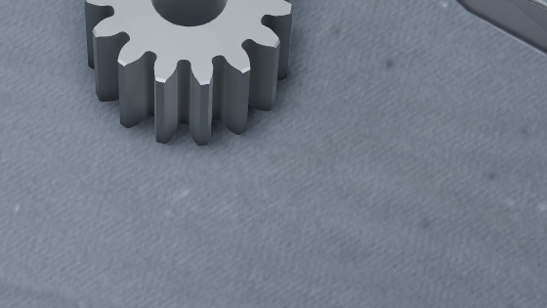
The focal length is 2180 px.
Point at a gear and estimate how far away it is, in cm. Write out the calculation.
Pixel: (200, 17)
Endpoints: (86, 34), (291, 22)
Size in pixels = √((291 - 86)² + (34 - 22)²) = 205 px
True size ≈ 4.3 cm
Distance = focal length · true size / size in pixels = 2180 · 4.3 / 205 = 45.7 cm
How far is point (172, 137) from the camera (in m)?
0.454
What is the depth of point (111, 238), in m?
0.441
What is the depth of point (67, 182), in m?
0.448
